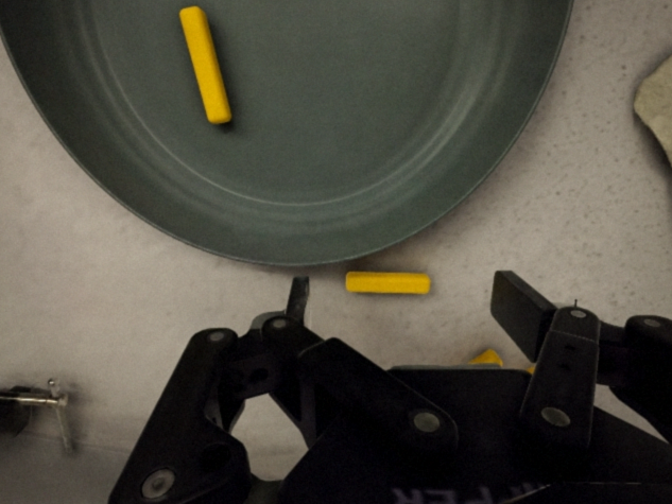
Please report the distance between the lens and the yellow stick seen at x=193, y=31. No need to be exact. -> 18 cm
Give me the direct distance from the yellow stick seen at x=193, y=31 to the black clamp seen at x=17, y=415. No need to be exact. -> 27 cm
How far does the camera sit from the black clamp seen at x=17, y=415? No need to be exact. -> 25 cm
